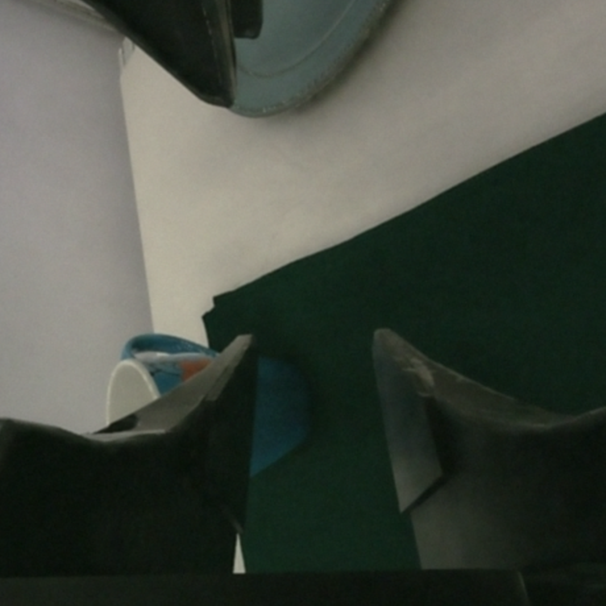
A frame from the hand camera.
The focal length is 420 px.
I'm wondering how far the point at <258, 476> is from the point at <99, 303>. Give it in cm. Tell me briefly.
Somewhere around 27.0 cm.
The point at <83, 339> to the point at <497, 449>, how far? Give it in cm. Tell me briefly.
I get 45.6 cm.
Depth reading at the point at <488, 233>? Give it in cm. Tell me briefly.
It's about 17.1 cm away.
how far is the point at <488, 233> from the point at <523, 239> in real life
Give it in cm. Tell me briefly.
Around 1.3 cm.
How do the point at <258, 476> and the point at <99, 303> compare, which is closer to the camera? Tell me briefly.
The point at <258, 476>.
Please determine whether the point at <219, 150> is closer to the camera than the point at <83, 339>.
yes
